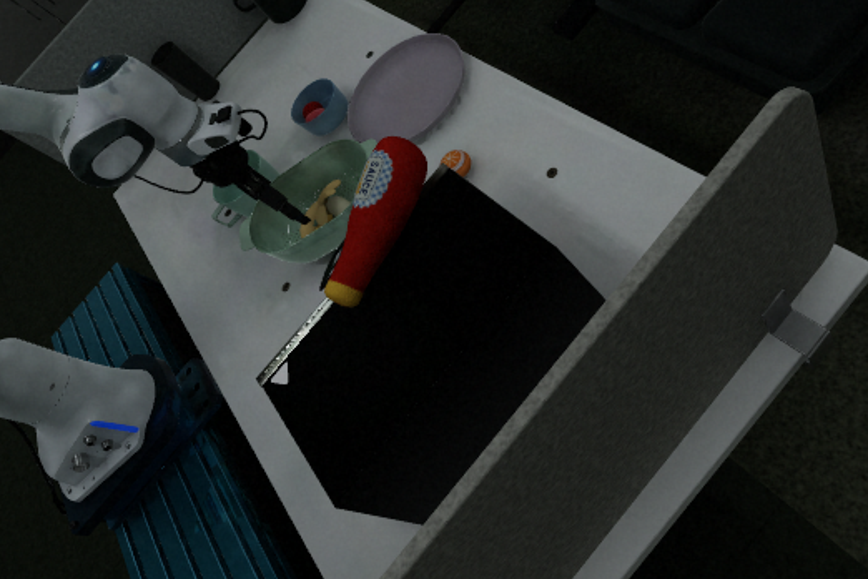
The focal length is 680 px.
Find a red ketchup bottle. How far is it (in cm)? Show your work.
Location: (388, 202)
Opposite edges: (345, 305), (407, 139)
Apparent size = sqrt((407 - 345)^2 + (305 - 139)^2) = 177 px
Physical size: about 21.8 cm
Depth = focal length * physical size / apparent size = 680 * 21.8 / 177 = 83.8 cm
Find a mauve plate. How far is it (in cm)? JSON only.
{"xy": [389, 87], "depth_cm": 137.0}
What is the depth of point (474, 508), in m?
0.557
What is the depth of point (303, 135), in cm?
144.4
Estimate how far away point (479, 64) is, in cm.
127.5
